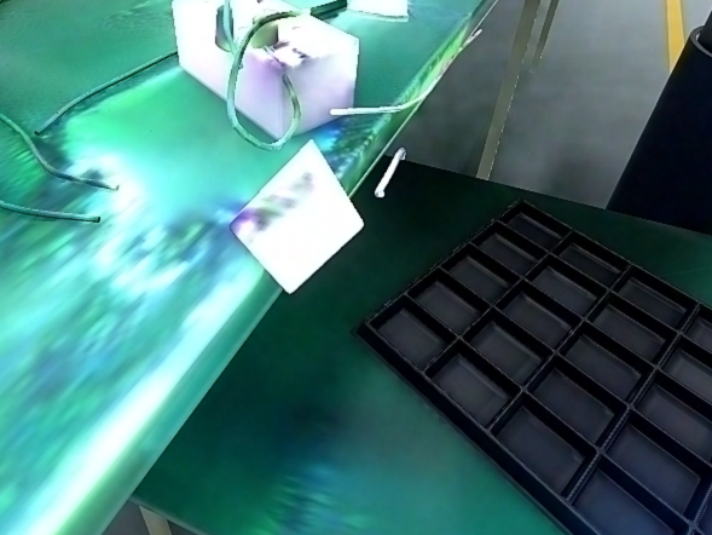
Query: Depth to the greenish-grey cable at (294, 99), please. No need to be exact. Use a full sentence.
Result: From the viewpoint of this photo, the greenish-grey cable at (294, 99) is 28 centimeters away.
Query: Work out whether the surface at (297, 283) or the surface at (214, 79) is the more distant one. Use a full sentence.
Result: Of the surface at (297, 283) and the surface at (214, 79), the one sitting further away is the surface at (214, 79).
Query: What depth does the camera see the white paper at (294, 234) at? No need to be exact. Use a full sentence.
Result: The distance between the lens and the white paper at (294, 234) is 26 centimeters.
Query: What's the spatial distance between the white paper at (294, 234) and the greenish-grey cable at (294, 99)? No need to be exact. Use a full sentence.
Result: The straight-line distance between the white paper at (294, 234) and the greenish-grey cable at (294, 99) is 8 centimeters.
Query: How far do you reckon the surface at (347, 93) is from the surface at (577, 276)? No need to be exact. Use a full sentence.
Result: Taking depth into account, the surface at (347, 93) and the surface at (577, 276) are 46 centimeters apart.
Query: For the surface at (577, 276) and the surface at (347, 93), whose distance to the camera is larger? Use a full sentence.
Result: Of the surface at (577, 276) and the surface at (347, 93), the one farther from the camera is the surface at (577, 276).
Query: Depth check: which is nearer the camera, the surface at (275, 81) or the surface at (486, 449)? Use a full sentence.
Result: The surface at (275, 81) and the surface at (486, 449) differ in depth, and the closer of them is the surface at (275, 81).
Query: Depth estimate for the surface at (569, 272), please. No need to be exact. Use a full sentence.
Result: The surface at (569, 272) is at a depth of 69 centimeters.
